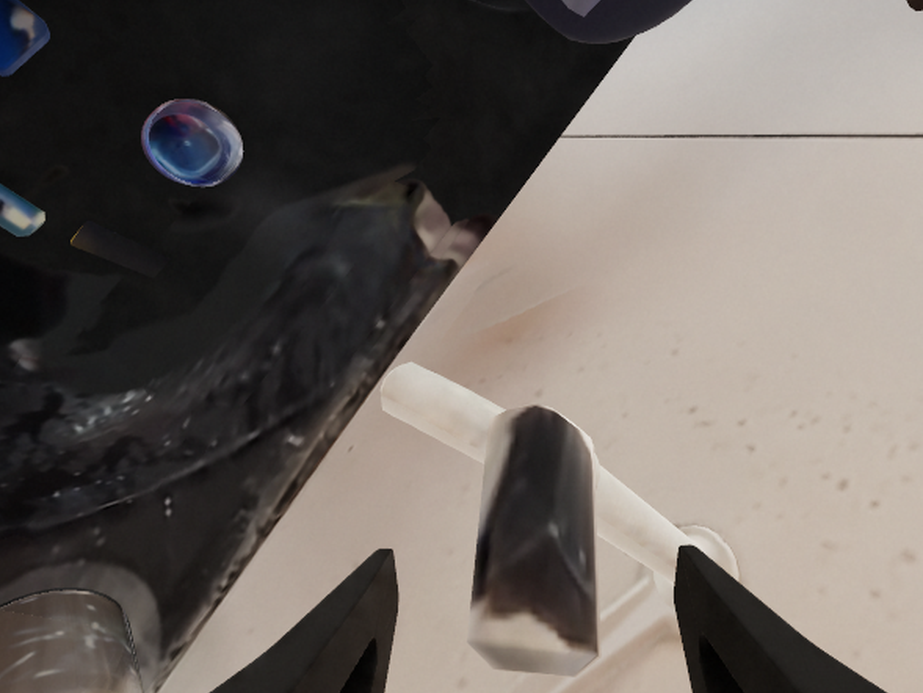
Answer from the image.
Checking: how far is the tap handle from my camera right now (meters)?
0.099
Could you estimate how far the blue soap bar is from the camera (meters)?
0.368
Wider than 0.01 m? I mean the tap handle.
yep
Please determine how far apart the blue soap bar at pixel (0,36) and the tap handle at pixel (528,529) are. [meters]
0.516
